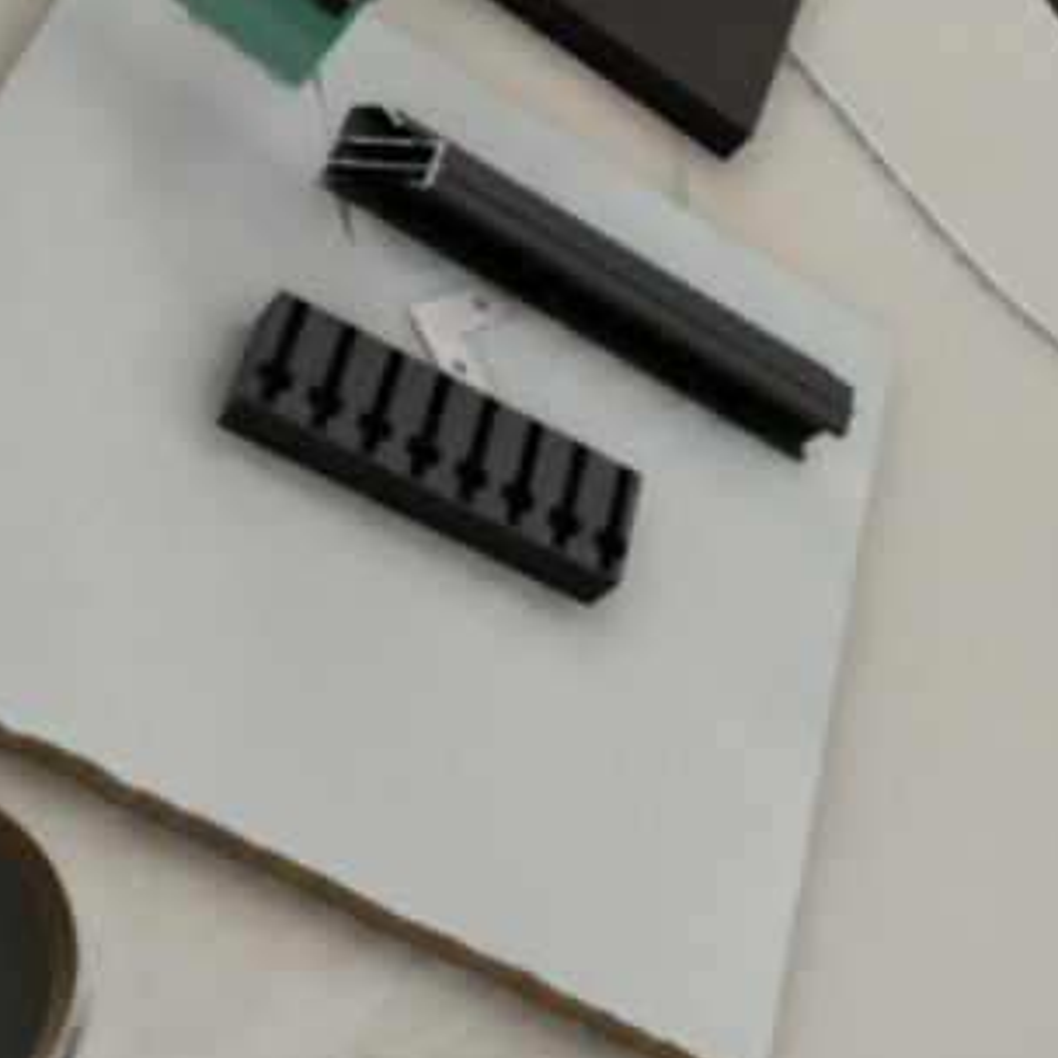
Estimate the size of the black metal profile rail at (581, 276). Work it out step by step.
Real span ~ 17.8 cm
Edge pixels: (334, 133), (848, 431)
Apparent span = sqrt((848 - 334)**2 + (431 - 133)**2) = 594 px
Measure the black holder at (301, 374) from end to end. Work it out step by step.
Real span ~ 11.9 cm
Edge pixels: (244, 354), (628, 546)
Apparent span = sqrt((628 - 244)**2 + (546 - 354)**2) = 429 px
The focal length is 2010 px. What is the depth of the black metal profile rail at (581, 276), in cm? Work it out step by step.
Depth = focal length * real span / apparent span = 2010 * 17.8 / 594 = 60.2 cm
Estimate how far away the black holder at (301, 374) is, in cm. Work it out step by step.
Depth = focal length * real span / apparent span = 2010 * 11.9 / 429 = 55.8 cm
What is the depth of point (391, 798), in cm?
50.1
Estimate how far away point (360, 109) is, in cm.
60.2
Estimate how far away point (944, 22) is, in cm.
81.6
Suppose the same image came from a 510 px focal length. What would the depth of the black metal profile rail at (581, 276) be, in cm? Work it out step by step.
Depth = focal length * real span / apparent span = 510 * 17.8 / 594 = 15.3 cm
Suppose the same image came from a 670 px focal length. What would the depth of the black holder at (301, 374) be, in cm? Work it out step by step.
Depth = focal length * real span / apparent span = 670 * 11.9 / 429 = 18.6 cm
